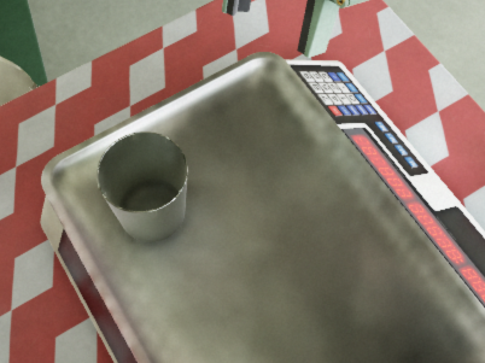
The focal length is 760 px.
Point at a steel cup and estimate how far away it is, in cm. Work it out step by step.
Location: (128, 168)
Endpoints: (99, 186), (186, 186)
Size in the image = 186 − 99 = 87 px
Real size ≈ 6.6 cm
Depth = focal length × real size / size in the image = 760 × 6.6 / 87 = 57.7 cm
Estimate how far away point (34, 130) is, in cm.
78.9
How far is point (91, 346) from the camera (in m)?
0.679
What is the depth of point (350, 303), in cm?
58.6
